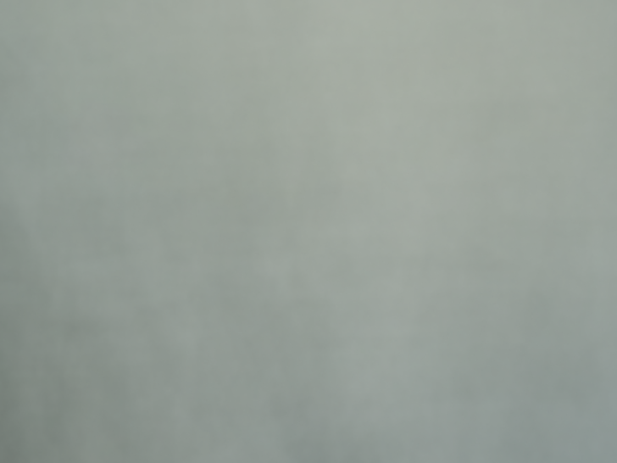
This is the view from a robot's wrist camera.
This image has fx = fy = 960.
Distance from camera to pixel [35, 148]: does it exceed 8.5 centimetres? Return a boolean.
true
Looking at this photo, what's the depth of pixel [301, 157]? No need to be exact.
15 centimetres
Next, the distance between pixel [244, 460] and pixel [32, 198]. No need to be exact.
5 centimetres
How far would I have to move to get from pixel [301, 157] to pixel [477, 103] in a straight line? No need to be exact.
3 centimetres
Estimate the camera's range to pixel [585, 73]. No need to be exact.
15 centimetres
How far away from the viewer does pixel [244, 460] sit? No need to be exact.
15 centimetres
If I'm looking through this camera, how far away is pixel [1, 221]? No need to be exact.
15 centimetres
